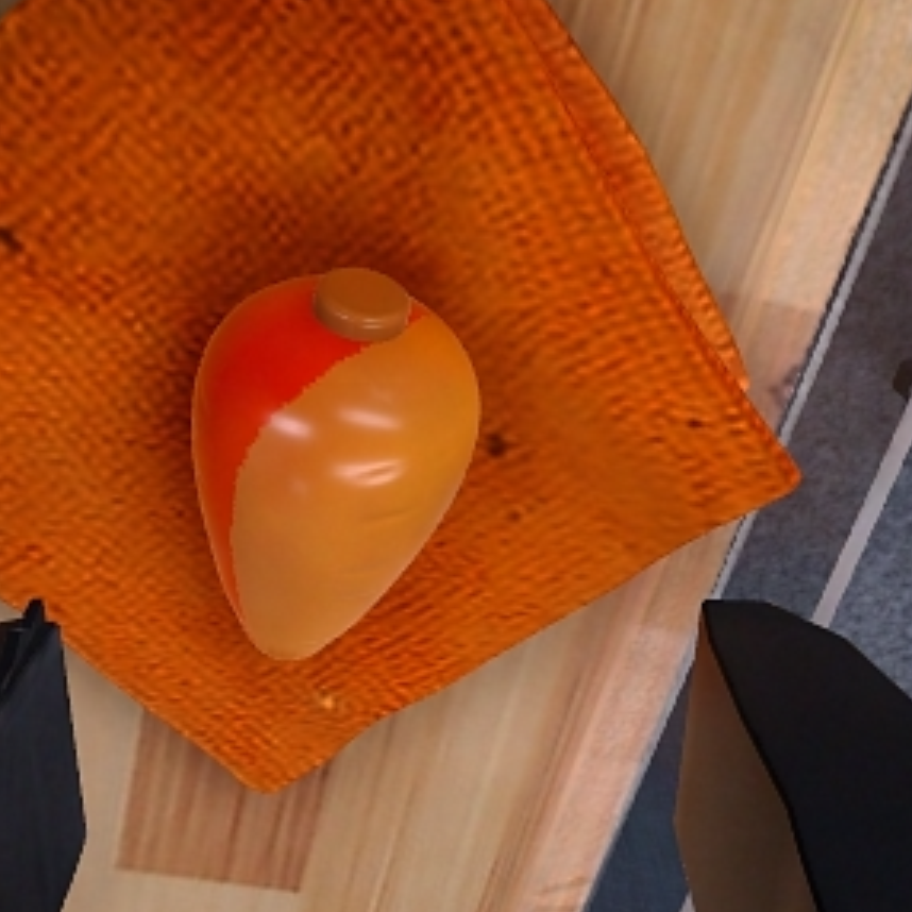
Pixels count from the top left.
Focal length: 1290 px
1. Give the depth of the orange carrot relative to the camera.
About 134 mm
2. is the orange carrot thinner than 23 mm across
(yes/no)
No
